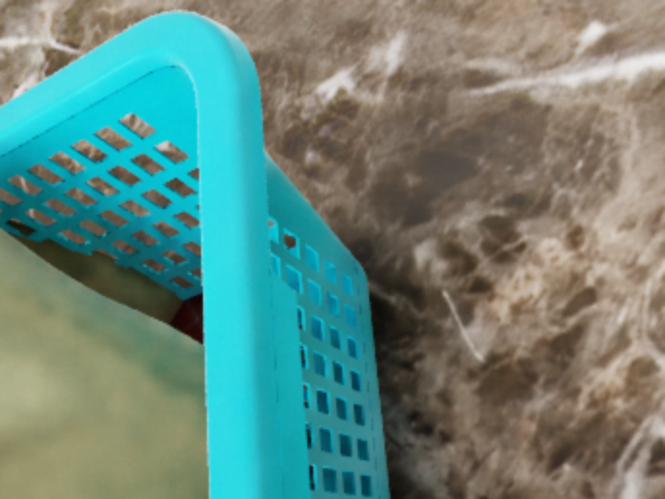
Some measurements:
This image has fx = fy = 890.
The distance between the lens and the teal plastic basket at 200,111 is 21 cm.
Depth comparison of the point at 186,53 and the point at 196,436: the farther is the point at 196,436.
Measured from the camera, the point at 464,432 is 27 cm away.
The camera sees the point at 221,93 at a depth of 21 cm.
Seen from the camera, the point at 549,362 lies at a depth of 26 cm.
In this image, the depth of the point at 497,267 is roughly 28 cm.
